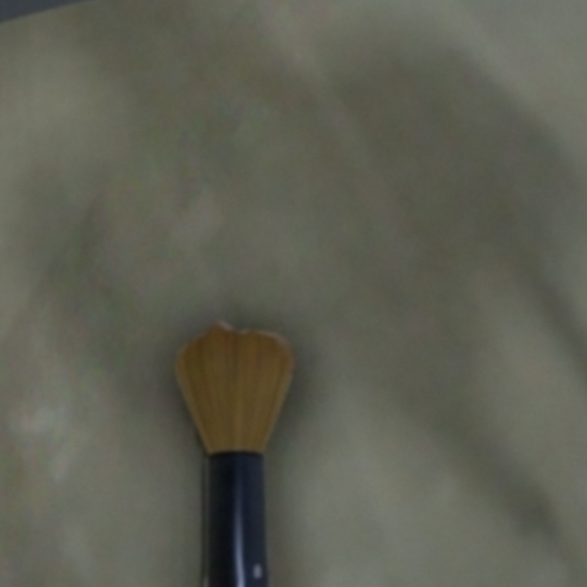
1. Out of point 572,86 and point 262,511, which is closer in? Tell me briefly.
Point 262,511 is the nearer one.
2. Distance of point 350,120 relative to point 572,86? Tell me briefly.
approx 94 millimeters
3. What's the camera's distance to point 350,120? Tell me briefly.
It's about 186 millimeters away.
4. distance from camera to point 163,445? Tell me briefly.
The depth is 136 millimeters.
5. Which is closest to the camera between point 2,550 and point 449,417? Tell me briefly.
Point 2,550 is closest.
